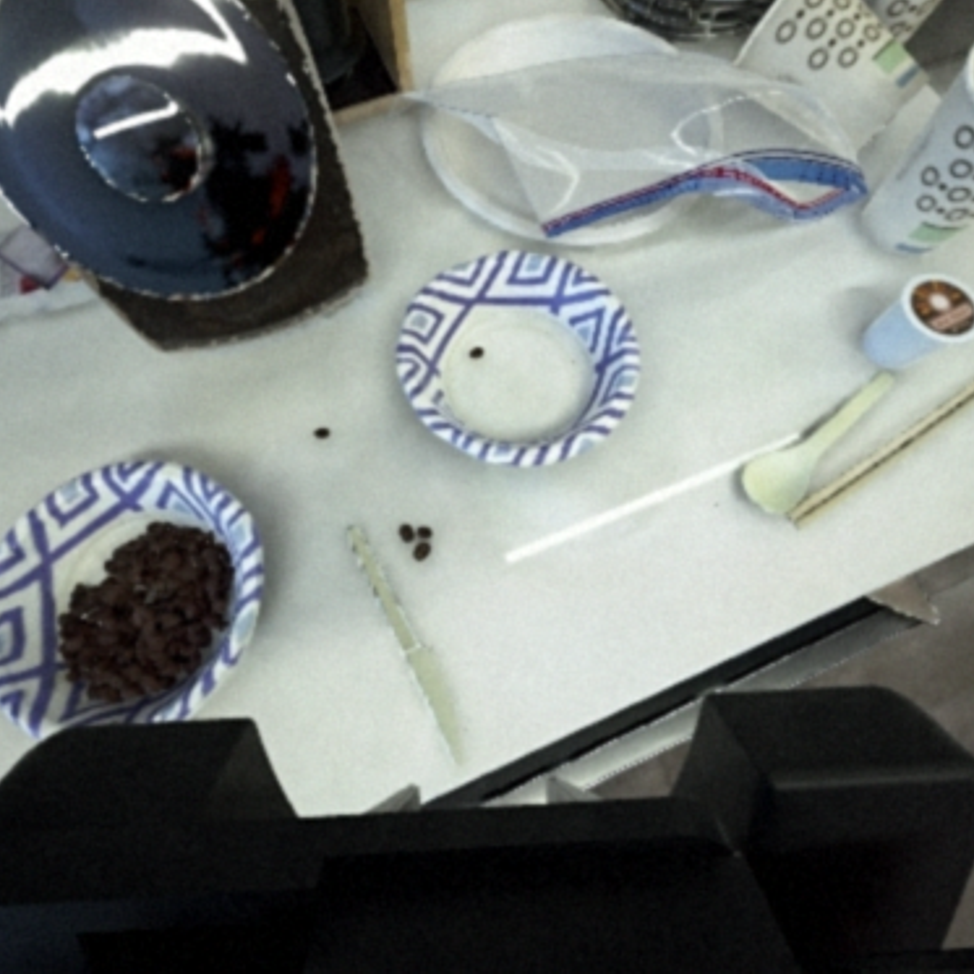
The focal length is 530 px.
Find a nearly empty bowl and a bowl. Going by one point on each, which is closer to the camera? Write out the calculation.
Nearly empty bowl: at (560, 314), depth ≈ 36.8 cm
Bowl: at (53, 544), depth ≈ 30.4 cm
Compare the depths: 30.4 < 36.8
Closer to the camera: bowl
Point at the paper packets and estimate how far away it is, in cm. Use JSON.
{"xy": [1, 291], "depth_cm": 37.6}
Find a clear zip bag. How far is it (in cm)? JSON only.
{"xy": [599, 139], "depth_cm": 32.8}
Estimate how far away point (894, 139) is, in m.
0.433
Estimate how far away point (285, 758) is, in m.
0.292
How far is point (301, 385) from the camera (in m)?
0.360
